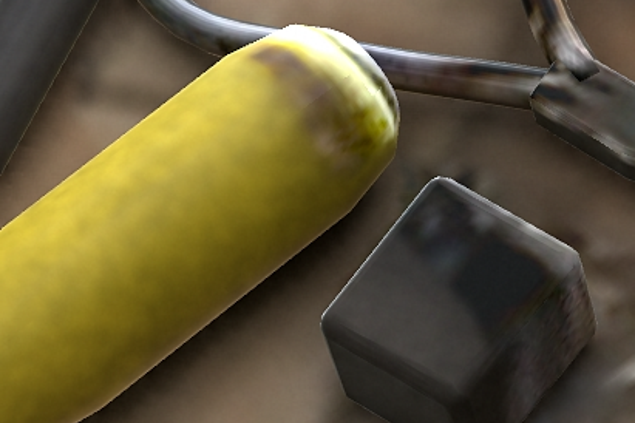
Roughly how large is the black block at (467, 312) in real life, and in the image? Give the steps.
Real span ≈ 3.2 cm
Endpoints: (383, 418), (535, 227)
Span in the image = √((535 − 383)² + (418 − 227)²) = 244 px
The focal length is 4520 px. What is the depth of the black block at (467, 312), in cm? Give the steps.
Depth = focal length × real span ÷ span in the image = 4520 × 3.2 ÷ 244 = 59.3 cm
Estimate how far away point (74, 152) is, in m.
0.619
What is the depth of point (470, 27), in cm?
62.1
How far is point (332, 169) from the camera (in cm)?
58.9
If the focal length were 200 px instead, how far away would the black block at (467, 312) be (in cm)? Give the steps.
Depth = focal length × real span ÷ span in the image = 200 × 3.2 ÷ 244 = 2.6 cm
